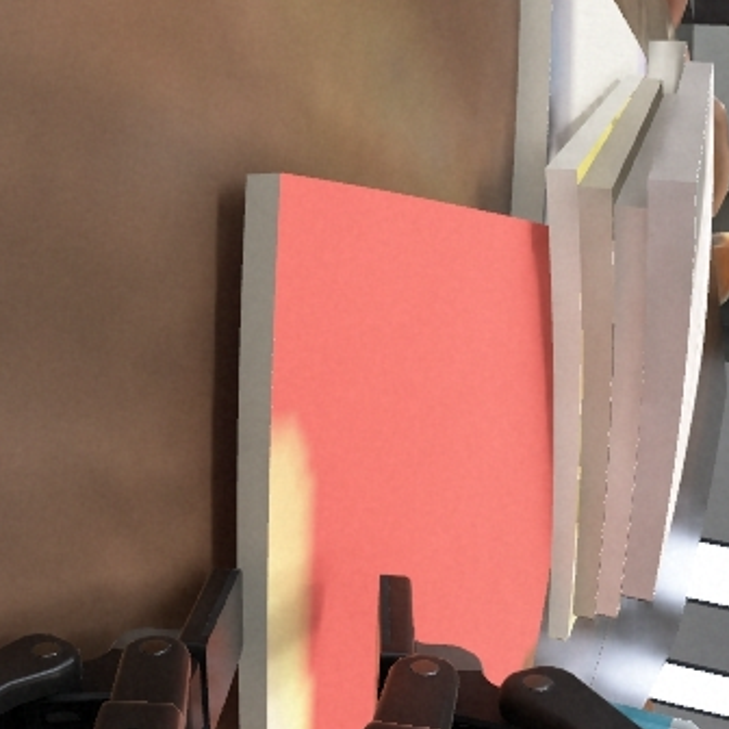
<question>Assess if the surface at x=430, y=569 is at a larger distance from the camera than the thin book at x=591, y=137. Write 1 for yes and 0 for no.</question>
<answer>0</answer>
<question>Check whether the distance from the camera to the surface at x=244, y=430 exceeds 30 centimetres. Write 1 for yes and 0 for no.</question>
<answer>0</answer>
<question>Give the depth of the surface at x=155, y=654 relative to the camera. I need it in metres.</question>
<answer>0.11 metres</answer>
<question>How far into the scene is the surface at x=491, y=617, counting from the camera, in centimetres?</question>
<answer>28 centimetres</answer>
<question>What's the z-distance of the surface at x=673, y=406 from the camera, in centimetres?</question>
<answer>26 centimetres</answer>
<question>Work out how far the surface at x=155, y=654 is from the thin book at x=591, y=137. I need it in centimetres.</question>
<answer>25 centimetres</answer>
